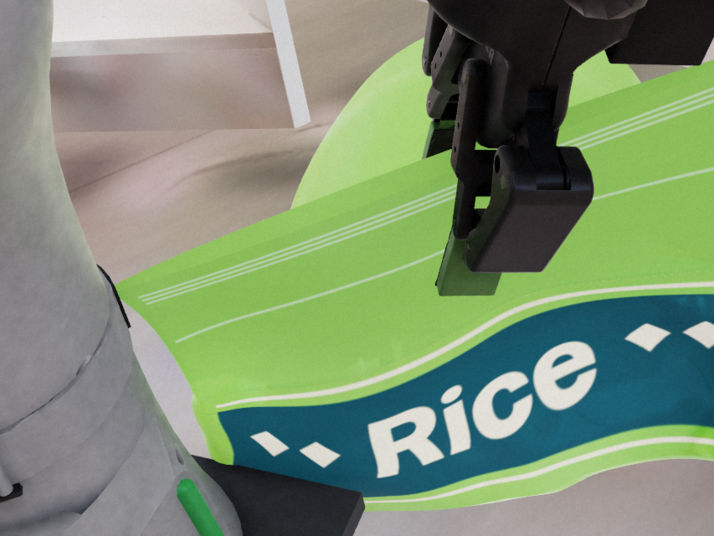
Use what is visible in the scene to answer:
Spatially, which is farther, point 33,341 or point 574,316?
point 574,316

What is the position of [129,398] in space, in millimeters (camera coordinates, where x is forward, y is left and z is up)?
(427, 89, -51)

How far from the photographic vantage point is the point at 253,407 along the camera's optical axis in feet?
1.733

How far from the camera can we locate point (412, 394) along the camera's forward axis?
517 mm

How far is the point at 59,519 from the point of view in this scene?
1.330 feet

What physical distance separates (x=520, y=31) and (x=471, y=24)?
0.051 ft

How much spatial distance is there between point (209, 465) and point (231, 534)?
0.071 metres

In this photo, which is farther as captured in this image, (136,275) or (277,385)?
(277,385)

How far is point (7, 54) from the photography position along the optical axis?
0.248 metres

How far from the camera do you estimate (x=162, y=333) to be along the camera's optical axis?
48.7 centimetres

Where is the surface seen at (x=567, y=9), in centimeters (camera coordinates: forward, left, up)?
(32.3, -6.2, 7.6)

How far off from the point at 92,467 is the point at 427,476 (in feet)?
0.616

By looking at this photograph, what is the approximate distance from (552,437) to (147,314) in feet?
0.662

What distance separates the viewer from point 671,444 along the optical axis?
0.532 metres

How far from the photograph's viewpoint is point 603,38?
33.7cm

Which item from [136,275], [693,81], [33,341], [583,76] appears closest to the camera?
[33,341]

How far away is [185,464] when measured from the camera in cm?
45.0

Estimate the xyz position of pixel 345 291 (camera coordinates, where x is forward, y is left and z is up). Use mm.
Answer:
(486, 5, -11)

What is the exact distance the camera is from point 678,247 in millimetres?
478

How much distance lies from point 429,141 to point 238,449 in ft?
0.635

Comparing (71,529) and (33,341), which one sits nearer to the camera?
(33,341)

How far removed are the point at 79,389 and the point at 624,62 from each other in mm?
220

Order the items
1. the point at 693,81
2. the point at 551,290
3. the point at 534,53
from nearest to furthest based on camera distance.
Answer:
the point at 534,53 → the point at 693,81 → the point at 551,290
